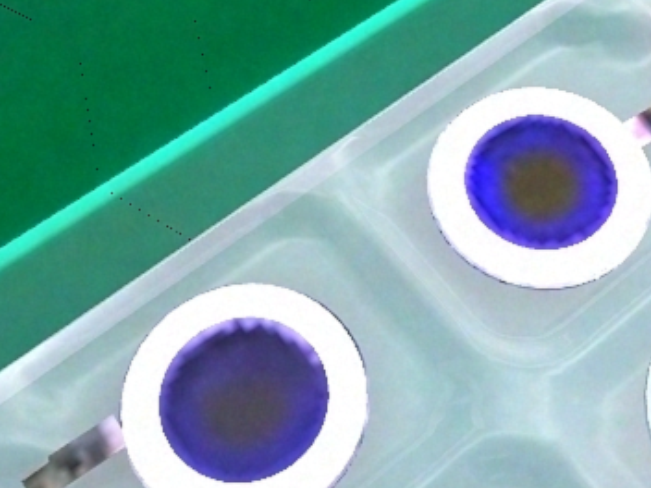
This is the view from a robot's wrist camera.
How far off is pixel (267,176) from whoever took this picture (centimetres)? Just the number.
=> 21.2
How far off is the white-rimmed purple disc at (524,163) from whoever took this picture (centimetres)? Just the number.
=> 19.3
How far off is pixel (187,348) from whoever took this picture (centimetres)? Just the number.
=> 18.2
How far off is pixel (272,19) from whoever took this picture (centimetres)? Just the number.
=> 22.9
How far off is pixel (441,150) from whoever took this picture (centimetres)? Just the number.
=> 19.5
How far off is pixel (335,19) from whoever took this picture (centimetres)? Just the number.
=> 22.8
